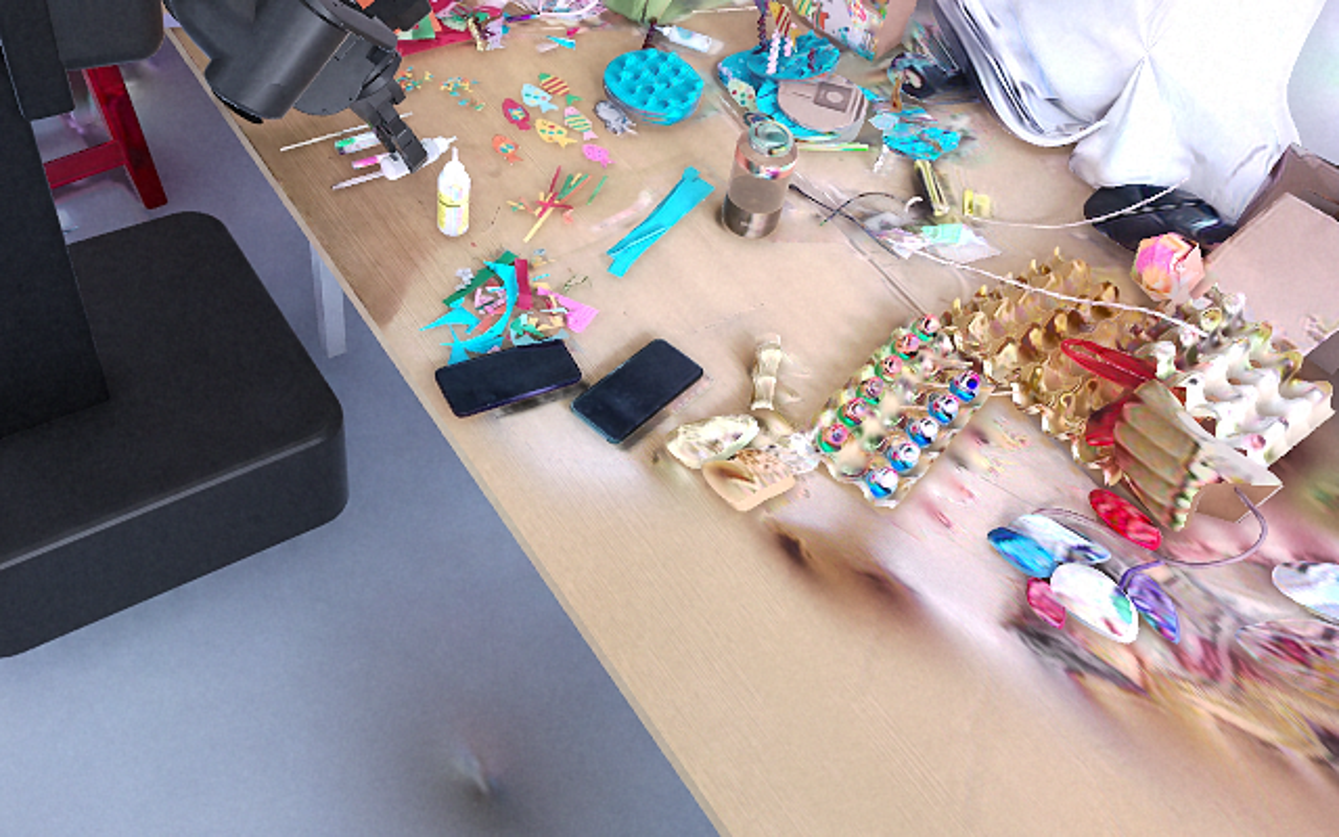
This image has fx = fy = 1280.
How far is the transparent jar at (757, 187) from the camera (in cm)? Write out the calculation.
Actual size ≈ 16.3 cm
Opposite edges: (745, 238), (774, 119)
Size in pixels = √((774 - 745)² + (238 - 119)²) = 122 px
Distance from the camera = focal length × actual size / size in pixels = 1280 × 16.3 / 122 = 171.0 cm
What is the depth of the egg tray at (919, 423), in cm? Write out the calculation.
Actual size ≈ 14.5 cm
Opposite edges: (856, 370), (940, 453)
Size in pixels = √((940 - 856)² + (453 - 370)²) = 118 px
Distance from the camera = focal length × actual size / size in pixels = 1280 × 14.5 / 118 = 157.3 cm
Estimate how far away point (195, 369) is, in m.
2.009
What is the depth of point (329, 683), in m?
2.043
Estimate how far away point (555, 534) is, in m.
1.396
